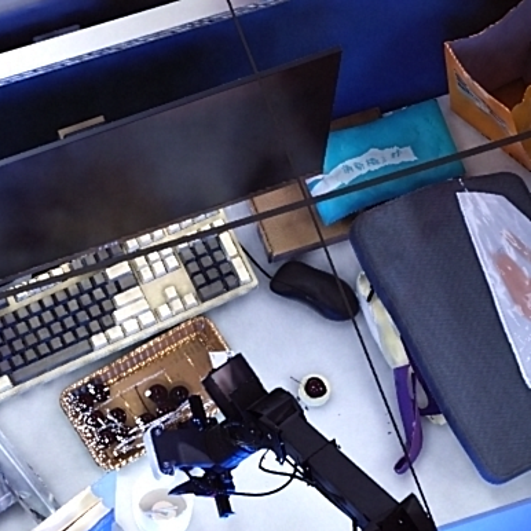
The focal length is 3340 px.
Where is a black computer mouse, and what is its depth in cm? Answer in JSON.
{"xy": [306, 282], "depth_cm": 450.6}
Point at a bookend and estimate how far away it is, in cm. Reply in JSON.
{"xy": [15, 484], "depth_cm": 442.1}
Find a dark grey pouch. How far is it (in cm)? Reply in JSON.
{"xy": [429, 263], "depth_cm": 444.8}
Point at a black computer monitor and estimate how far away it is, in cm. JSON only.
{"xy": [57, 187], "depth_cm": 416.4}
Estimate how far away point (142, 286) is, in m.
4.513
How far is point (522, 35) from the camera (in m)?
4.523
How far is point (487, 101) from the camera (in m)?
4.367
